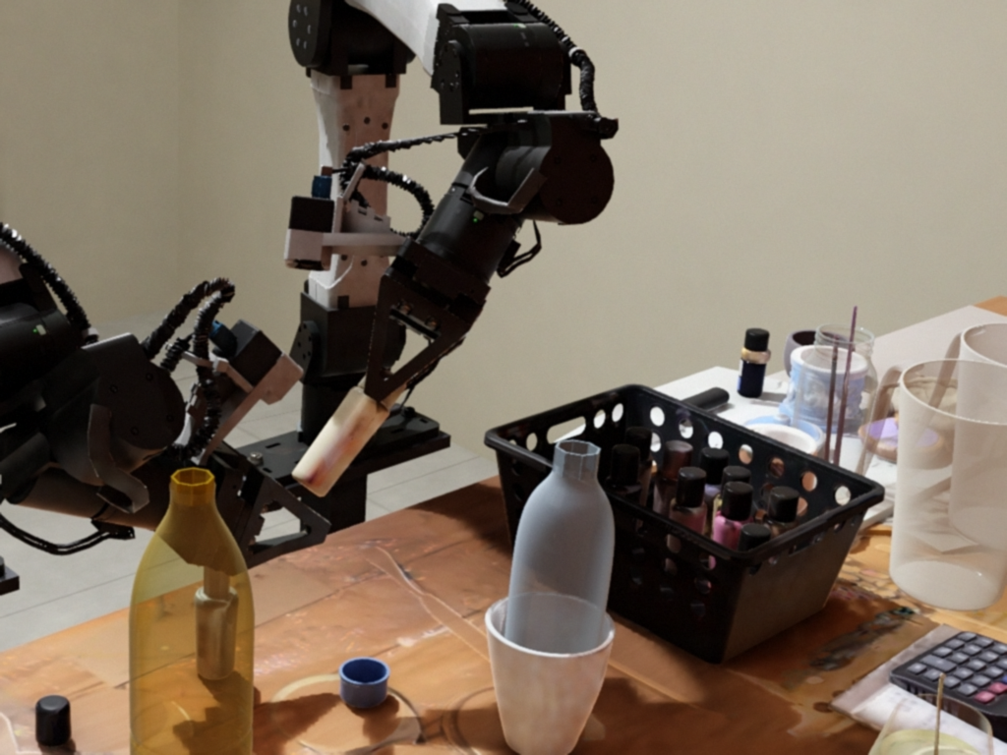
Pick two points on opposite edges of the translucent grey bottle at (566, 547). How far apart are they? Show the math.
Physical span ~ 6.1 cm
Edges: (516, 540), (613, 554)
Span in pixels = sqrt((613 - 516)**2 + (554 - 540)**2) = 98 px
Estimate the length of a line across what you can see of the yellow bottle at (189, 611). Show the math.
Physical span ~ 6.7 cm
Edges: (129, 611), (254, 611)
Span in pixels = 254 - 129 = 125 px
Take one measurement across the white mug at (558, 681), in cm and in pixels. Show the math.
Physical span ~ 7.0 cm
Edges: (491, 672), (600, 688)
Span in pixels = sqrt((600 - 491)**2 + (688 - 672)**2) = 110 px
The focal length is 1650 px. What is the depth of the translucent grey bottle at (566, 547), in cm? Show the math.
Depth = focal length * physical span / span in pixels = 1650 * 6.1 / 98 = 102.7 cm
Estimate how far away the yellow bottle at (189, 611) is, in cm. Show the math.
Depth = focal length * physical span / span in pixels = 1650 * 6.7 / 125 = 88.4 cm
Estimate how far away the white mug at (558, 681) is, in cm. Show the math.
Depth = focal length * physical span / span in pixels = 1650 * 7.0 / 110 = 105.0 cm
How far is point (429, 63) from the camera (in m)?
1.147
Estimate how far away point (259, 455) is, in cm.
141.0
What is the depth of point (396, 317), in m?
1.137
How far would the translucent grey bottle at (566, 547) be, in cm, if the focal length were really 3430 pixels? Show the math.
Depth = focal length * physical span / span in pixels = 3430 * 6.1 / 98 = 213.5 cm
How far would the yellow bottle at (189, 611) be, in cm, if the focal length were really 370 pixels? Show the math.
Depth = focal length * physical span / span in pixels = 370 * 6.7 / 125 = 19.8 cm
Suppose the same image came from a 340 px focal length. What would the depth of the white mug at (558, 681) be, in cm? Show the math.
Depth = focal length * physical span / span in pixels = 340 * 7.0 / 110 = 21.6 cm
